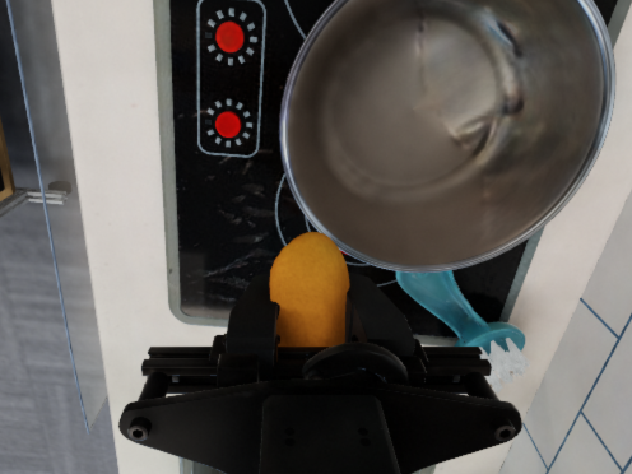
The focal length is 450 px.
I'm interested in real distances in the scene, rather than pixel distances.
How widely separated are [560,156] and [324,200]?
96mm

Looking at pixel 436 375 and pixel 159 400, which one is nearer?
pixel 159 400

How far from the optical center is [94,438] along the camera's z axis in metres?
1.224

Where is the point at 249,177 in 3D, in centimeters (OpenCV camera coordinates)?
(-3.3, -2.9, 22.4)

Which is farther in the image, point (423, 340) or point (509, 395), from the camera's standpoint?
point (509, 395)

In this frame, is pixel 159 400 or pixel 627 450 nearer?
pixel 159 400

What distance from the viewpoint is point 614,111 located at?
21.9 centimetres

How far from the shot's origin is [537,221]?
0.612 feet

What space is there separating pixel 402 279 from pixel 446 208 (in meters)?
0.046

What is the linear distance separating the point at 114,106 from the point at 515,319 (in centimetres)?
24.6

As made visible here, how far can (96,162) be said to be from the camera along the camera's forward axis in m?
0.222

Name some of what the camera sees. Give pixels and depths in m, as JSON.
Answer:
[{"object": "metal container", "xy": [515, 115], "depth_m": 0.209}]

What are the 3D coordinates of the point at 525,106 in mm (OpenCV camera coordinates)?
(90, -56, 204)

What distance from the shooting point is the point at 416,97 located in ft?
0.684

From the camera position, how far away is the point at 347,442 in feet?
0.314

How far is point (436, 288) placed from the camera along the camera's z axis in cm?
25.1

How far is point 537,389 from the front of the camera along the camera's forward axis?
11.61 inches

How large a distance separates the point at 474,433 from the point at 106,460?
1.451 meters
